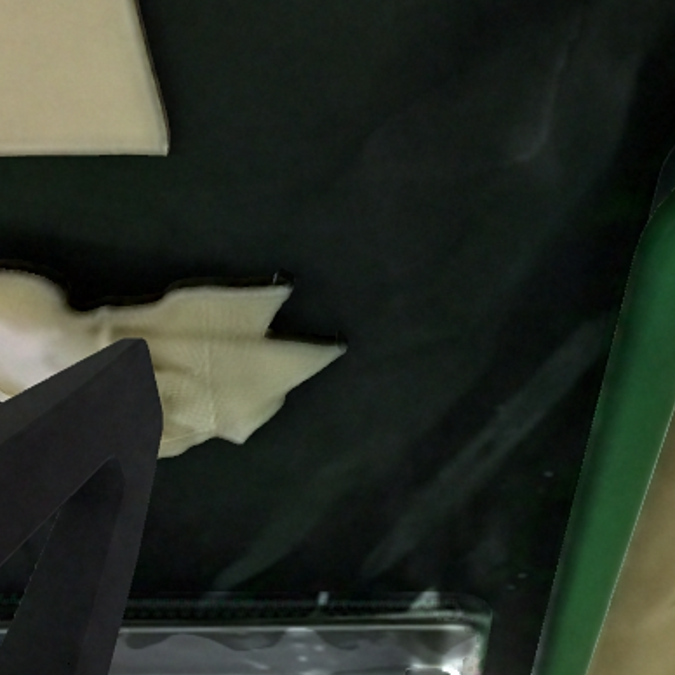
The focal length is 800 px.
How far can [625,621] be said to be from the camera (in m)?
0.190

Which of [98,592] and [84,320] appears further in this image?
[84,320]

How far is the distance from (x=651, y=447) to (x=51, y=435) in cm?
9.9

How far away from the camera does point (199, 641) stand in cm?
25.9

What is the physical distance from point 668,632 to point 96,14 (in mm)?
193

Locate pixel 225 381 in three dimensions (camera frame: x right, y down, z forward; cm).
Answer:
(-2.4, 0.9, 18.1)

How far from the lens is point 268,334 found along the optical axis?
178mm

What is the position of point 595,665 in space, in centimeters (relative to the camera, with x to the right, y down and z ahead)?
(6.6, 8.3, 20.4)

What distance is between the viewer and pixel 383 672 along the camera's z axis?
267 mm

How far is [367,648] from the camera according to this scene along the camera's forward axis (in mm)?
258

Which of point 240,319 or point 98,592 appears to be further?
point 240,319

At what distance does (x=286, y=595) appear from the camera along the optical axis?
0.250 m

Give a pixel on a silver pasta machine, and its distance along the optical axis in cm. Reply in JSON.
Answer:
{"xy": [315, 642], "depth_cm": 25.7}

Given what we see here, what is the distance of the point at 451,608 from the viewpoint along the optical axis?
24.4 cm

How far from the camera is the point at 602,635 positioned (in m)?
0.196

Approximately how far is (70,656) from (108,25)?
0.099m
